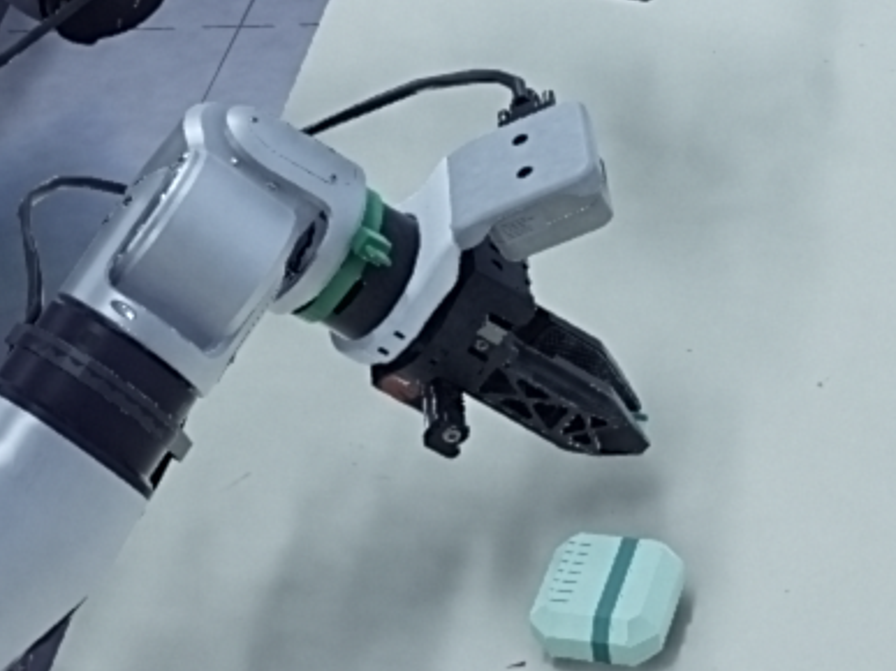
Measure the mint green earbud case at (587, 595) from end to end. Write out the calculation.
Real span: about 4.7 cm
Edge pixels: (539, 590), (676, 607)
Span in pixels = sqrt((676 - 539)^2 + (607 - 590)^2) = 138 px
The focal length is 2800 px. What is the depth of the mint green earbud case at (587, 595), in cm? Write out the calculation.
Depth = focal length * real span / span in pixels = 2800 * 4.7 / 138 = 95.4 cm
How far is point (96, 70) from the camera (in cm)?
294.9
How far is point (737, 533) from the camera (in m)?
1.01
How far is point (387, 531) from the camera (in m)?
1.04
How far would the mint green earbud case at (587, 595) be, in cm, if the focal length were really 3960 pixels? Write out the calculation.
Depth = focal length * real span / span in pixels = 3960 * 4.7 / 138 = 134.9 cm
